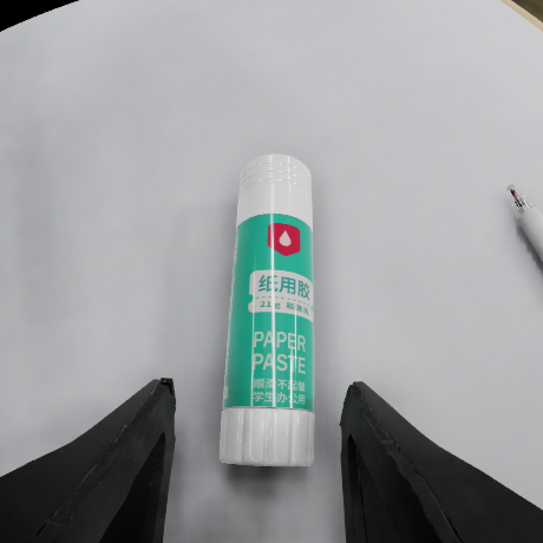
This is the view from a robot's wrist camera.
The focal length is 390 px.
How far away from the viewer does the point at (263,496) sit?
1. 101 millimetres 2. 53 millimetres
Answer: 1. 101 millimetres
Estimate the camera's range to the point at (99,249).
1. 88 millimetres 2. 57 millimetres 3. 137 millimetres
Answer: 3. 137 millimetres
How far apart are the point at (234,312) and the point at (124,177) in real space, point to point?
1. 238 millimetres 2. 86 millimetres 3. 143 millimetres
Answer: 2. 86 millimetres
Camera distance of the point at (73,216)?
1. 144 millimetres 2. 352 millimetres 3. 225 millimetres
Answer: 1. 144 millimetres
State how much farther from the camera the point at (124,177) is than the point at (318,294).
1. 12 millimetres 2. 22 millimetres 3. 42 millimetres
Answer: 2. 22 millimetres
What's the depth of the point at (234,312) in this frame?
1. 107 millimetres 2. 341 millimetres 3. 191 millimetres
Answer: 1. 107 millimetres
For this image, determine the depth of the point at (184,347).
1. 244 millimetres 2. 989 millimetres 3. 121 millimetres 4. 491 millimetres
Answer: 3. 121 millimetres
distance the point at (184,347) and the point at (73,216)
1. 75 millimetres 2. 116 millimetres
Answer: 1. 75 millimetres
